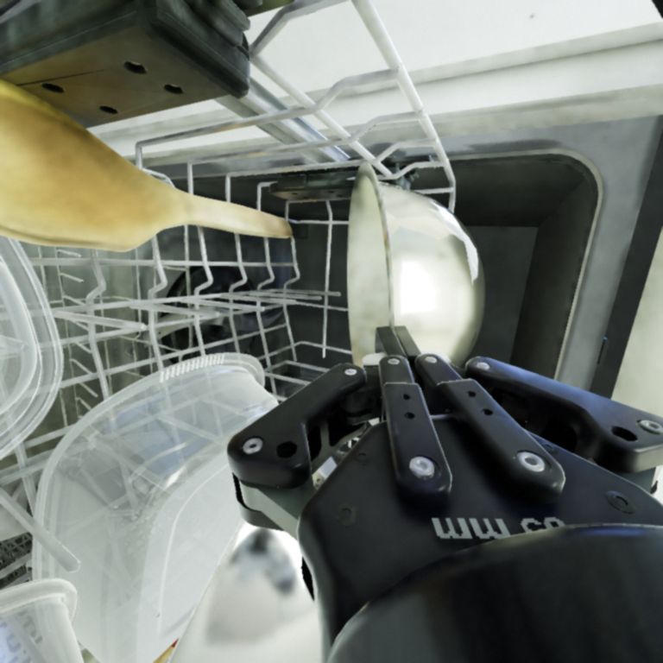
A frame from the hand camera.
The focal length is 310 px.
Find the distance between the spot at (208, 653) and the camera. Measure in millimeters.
Depth: 180 millimeters.

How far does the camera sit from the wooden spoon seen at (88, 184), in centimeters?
13.6 centimeters, roughly.

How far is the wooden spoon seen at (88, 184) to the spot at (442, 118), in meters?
Straight line: 0.284 meters.

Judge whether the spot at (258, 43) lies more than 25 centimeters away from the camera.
Nope.

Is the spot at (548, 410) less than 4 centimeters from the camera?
Nope.

